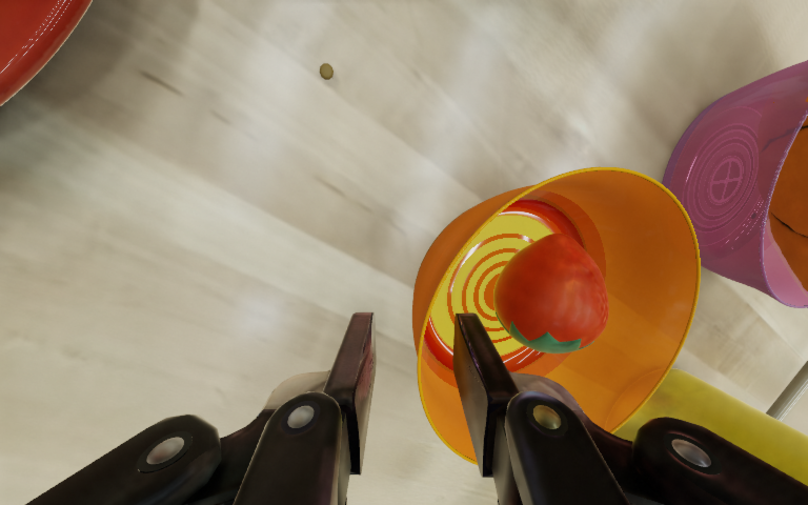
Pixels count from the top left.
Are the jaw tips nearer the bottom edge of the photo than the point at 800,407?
nope
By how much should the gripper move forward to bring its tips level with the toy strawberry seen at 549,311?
0.010 m
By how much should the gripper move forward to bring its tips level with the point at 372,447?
0.036 m
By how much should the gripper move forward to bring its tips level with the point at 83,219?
0.012 m
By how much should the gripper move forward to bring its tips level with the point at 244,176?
0.025 m
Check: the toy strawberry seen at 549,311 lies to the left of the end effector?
nope
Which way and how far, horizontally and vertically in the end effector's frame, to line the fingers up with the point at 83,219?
0.112 m left / 0.038 m up
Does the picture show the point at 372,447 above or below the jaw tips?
below
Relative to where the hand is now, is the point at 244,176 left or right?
left
